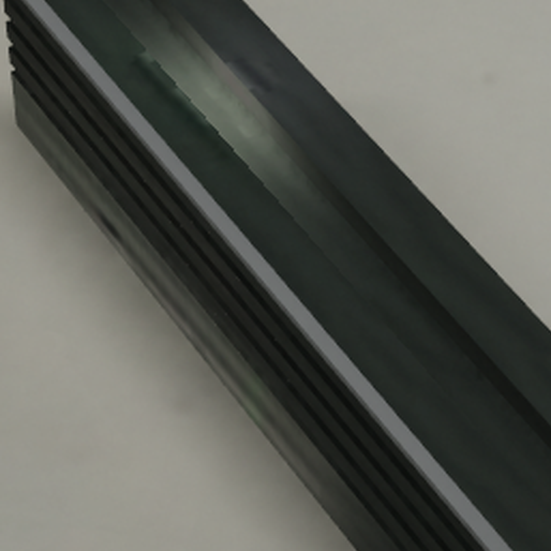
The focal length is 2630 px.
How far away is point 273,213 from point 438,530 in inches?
3.12

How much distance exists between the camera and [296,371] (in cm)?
51.3

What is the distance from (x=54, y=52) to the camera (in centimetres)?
57.0

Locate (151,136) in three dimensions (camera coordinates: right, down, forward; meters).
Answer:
(-0.025, -0.028, 0.539)

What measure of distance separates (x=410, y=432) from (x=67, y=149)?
0.137m

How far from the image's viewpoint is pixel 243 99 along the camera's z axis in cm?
55.4

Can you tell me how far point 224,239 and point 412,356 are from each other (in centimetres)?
4.9

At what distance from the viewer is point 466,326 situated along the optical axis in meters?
0.500

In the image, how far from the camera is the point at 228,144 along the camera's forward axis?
0.537 meters

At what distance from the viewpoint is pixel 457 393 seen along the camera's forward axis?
496 millimetres

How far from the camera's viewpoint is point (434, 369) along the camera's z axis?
0.501m

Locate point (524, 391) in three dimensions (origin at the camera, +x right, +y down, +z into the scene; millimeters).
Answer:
(46, 22, 488)

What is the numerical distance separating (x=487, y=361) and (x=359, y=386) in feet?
0.085

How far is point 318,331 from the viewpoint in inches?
19.66

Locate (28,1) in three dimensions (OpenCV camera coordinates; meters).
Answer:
(-0.053, -0.059, 0.570)

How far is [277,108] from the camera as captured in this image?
0.545 metres
